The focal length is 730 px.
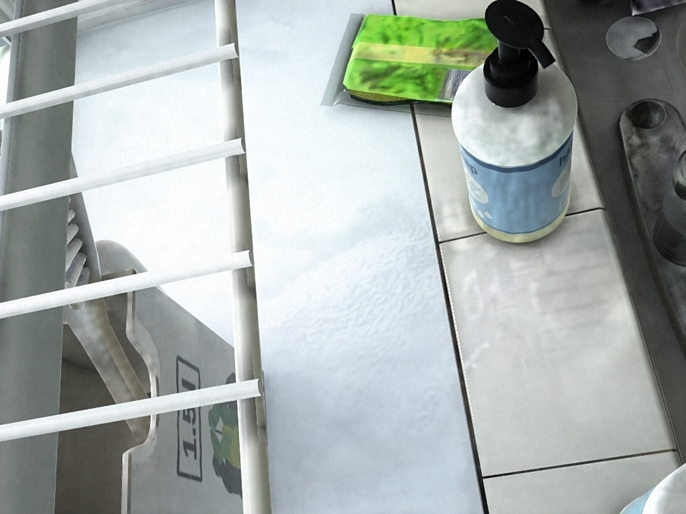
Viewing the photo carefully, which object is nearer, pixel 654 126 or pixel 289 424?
pixel 289 424

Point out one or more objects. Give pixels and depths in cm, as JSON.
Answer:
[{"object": "wire shelf", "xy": [36, 327], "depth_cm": 16.3}]

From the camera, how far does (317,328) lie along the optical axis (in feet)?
1.599

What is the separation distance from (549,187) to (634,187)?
0.174 metres

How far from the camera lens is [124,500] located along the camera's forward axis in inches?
11.20

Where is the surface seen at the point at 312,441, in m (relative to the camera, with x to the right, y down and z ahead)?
(-0.019, 0.116, 0.459)

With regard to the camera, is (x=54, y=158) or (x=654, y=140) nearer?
(x=54, y=158)

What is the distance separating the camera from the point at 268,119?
0.565 metres

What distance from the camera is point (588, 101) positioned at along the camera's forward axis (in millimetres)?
606

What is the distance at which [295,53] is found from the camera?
1.915 feet

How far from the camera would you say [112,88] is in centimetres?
16.5

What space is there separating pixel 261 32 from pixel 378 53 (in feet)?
0.375

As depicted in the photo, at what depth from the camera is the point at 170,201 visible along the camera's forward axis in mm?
556

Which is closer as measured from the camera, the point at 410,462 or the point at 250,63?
the point at 410,462

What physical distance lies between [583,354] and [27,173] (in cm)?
35.7

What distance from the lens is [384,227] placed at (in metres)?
0.505

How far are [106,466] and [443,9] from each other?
408 mm

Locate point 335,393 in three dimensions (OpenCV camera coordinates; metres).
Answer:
(-0.004, 0.088, 0.467)
